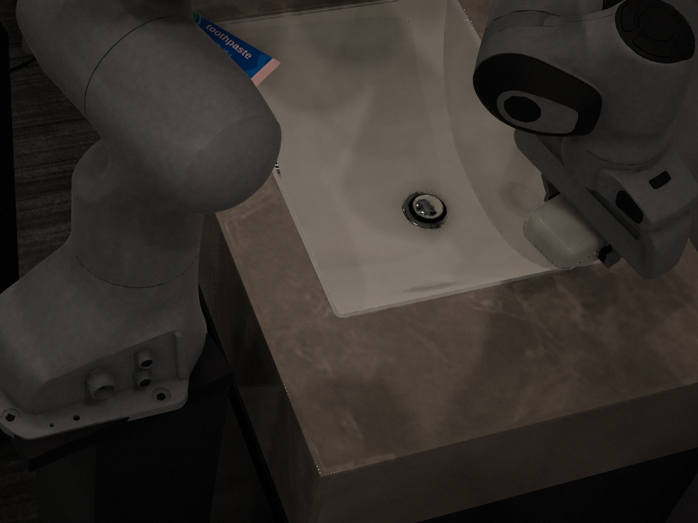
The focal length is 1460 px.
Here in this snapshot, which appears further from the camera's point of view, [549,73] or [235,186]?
[549,73]

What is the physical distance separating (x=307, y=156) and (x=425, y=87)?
18.5cm

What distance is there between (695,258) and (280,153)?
50.3 cm

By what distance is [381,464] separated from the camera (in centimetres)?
136.6

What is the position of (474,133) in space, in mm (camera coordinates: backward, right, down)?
(-1778, 154, -156)

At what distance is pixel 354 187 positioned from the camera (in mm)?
1760

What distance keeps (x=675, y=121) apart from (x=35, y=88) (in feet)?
4.79

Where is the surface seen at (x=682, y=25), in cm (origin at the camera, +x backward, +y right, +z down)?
(-118.7, 27.2, -19.3)

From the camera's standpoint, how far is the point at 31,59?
8.942ft

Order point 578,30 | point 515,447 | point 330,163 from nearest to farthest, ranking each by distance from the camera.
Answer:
point 578,30 → point 515,447 → point 330,163

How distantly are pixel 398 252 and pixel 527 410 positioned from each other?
344 millimetres

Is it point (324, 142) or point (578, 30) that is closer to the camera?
point (578, 30)

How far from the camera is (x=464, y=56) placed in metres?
1.78

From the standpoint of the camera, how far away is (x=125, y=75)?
1044 millimetres

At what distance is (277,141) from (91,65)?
5.75 inches

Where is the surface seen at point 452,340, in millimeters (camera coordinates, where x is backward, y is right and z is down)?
(-1462, 104, 80)

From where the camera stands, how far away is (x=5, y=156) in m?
1.75

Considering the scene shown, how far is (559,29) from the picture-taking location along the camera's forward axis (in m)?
1.20

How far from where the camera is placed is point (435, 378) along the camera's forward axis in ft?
4.69

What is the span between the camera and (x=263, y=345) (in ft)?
4.72

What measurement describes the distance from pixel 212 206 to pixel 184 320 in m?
0.24

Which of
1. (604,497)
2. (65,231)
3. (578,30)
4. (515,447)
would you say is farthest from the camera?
(65,231)

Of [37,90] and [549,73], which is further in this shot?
[37,90]
